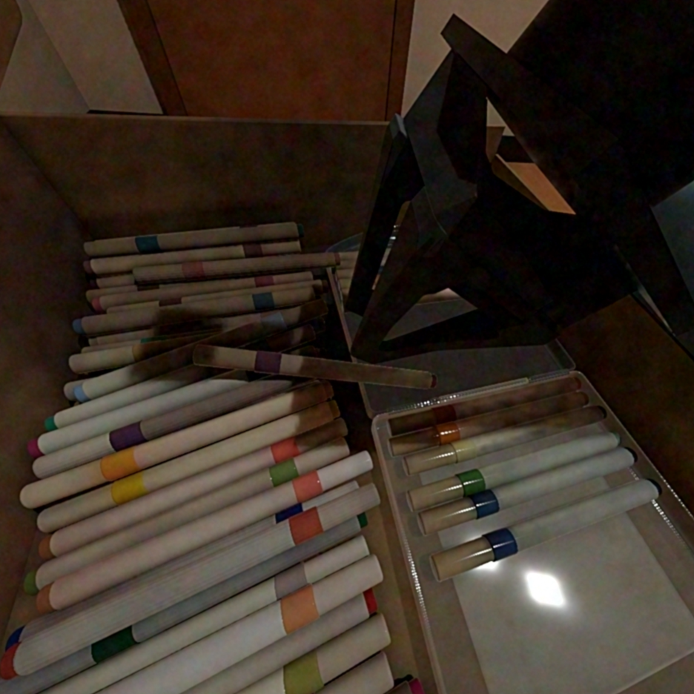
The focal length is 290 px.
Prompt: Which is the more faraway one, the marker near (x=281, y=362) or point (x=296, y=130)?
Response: point (x=296, y=130)

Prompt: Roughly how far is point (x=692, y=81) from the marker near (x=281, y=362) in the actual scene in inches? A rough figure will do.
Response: roughly 6 inches

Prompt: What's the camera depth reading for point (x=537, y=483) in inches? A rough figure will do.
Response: roughly 5 inches

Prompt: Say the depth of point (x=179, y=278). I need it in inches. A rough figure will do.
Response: roughly 8 inches

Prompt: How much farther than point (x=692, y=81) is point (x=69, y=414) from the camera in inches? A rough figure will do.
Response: roughly 4 inches

